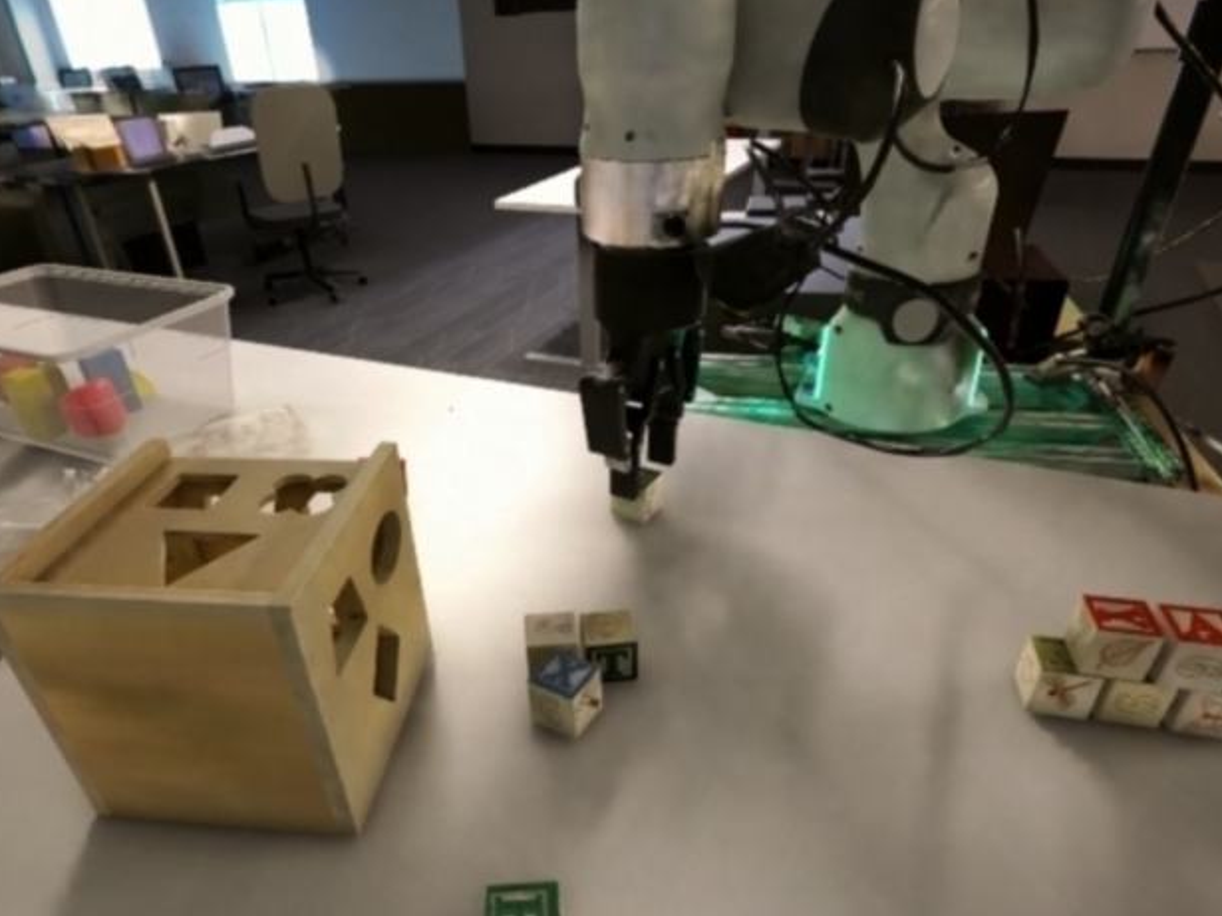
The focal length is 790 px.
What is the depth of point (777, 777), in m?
0.401
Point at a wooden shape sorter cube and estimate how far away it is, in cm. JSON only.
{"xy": [122, 658], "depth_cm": 33.1}
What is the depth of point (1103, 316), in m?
0.870
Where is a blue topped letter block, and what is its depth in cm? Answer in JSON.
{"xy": [557, 702], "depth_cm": 41.7}
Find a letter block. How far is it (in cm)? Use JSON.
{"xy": [1042, 692], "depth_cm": 41.9}
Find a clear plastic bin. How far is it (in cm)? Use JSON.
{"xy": [8, 328], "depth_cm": 85.7}
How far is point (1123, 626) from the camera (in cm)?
39.3
